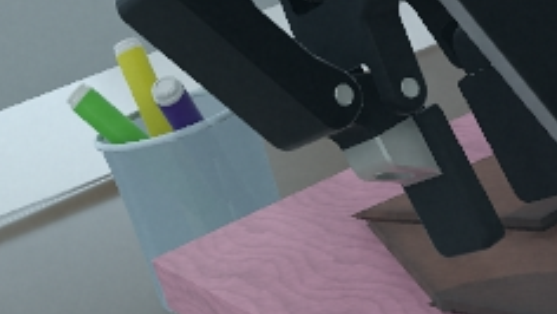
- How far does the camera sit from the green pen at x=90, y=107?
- approximately 27.4 inches
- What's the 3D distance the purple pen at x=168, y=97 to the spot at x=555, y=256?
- approximately 12.8 inches
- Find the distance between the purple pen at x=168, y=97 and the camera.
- approximately 25.5 inches
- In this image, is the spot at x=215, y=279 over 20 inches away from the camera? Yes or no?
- no
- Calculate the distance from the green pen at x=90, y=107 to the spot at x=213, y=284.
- approximately 11.3 inches
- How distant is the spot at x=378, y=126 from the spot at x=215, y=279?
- approximately 5.4 inches
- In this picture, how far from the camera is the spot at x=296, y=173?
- approximately 35.0 inches
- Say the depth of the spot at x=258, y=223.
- approximately 18.7 inches
